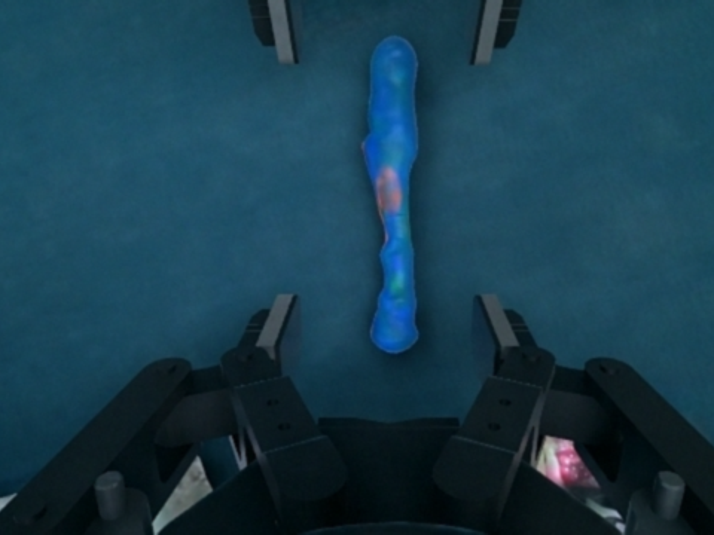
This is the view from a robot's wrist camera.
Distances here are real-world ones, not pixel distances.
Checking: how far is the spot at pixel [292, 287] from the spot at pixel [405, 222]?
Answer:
2.1 inches
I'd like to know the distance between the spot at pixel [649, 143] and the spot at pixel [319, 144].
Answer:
5.5 inches
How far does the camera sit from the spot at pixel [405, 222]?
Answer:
9.2 inches
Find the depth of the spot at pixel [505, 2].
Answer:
7.1 inches
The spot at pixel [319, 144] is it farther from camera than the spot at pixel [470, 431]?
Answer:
yes
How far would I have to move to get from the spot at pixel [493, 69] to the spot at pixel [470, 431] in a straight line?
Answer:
7.2 inches
